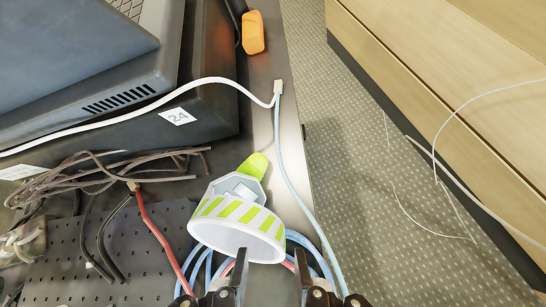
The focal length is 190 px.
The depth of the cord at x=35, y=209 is 0.352 meters.
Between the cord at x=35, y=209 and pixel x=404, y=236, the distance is 1.106 meters.
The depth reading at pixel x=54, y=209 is 0.351 meters.
